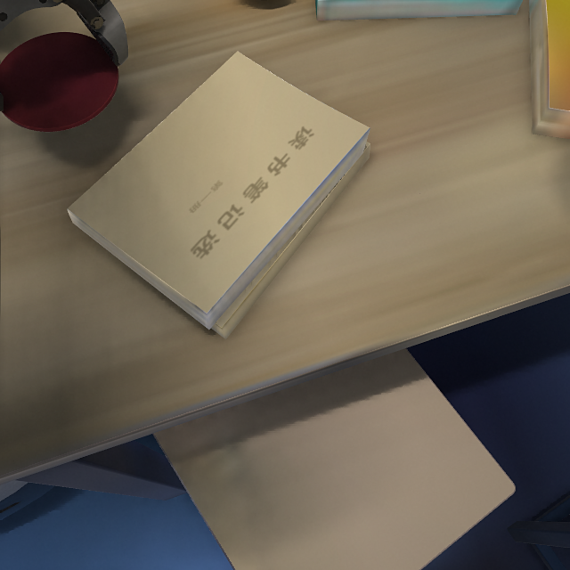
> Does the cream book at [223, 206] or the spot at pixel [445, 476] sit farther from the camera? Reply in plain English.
Probably the spot at pixel [445, 476].
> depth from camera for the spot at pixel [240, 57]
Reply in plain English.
That's 456 millimetres.
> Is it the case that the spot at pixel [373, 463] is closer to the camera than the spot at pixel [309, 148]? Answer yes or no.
no
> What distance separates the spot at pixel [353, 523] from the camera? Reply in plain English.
626 millimetres from the camera.
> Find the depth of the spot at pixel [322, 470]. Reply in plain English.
Around 646 millimetres.
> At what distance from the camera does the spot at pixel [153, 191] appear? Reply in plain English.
It's about 409 millimetres away.
